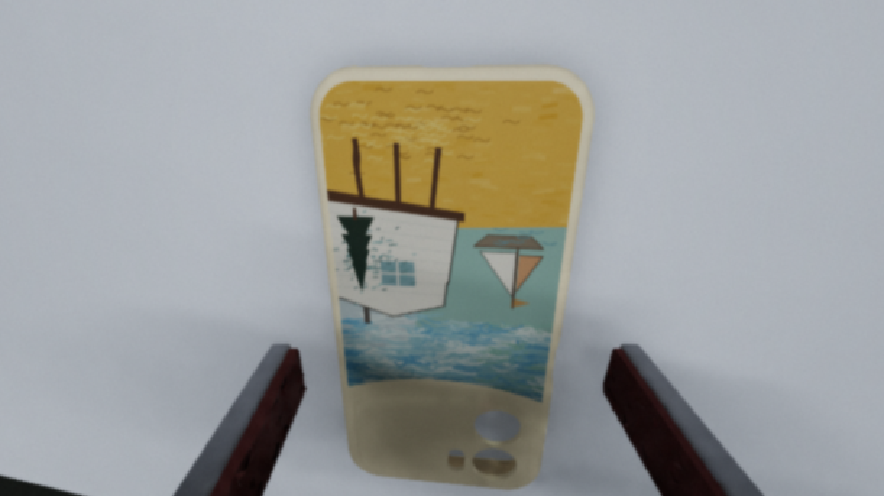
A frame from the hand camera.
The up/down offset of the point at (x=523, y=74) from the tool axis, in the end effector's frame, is 0.08 m up.
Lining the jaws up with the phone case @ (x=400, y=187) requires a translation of 0.02 m left and 0.05 m up.
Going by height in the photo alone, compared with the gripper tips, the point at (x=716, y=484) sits lower.
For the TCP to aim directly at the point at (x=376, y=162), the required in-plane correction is 0.02 m left and 0.06 m up.
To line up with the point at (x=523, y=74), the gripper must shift right.
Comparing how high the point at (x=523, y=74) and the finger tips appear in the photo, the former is higher.
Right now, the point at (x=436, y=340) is 0.02 m from the gripper tips.
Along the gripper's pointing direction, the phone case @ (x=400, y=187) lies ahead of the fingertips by 0.02 m.
